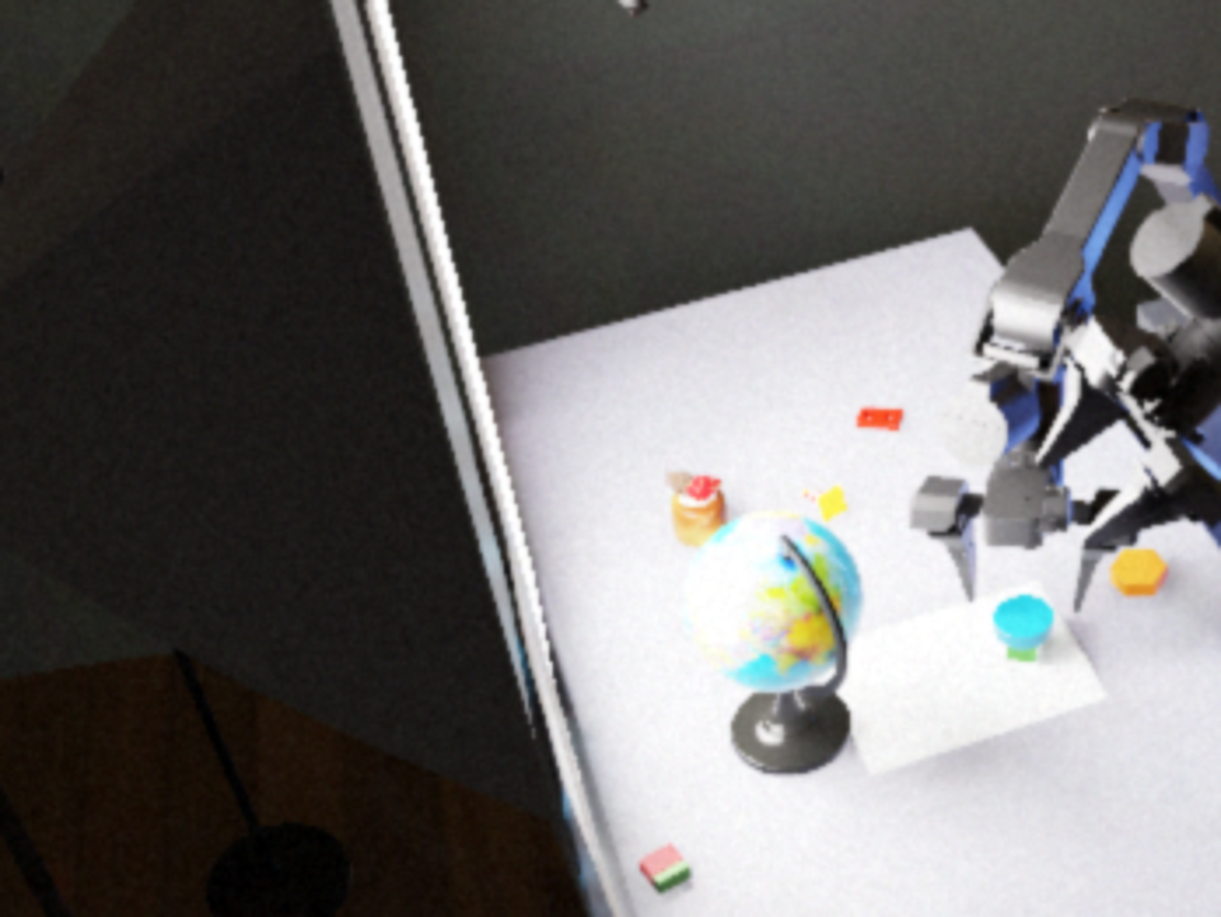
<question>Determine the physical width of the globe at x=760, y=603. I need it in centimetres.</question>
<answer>12 centimeters.</answer>
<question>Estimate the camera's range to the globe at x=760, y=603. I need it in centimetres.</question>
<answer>133 centimeters.</answer>
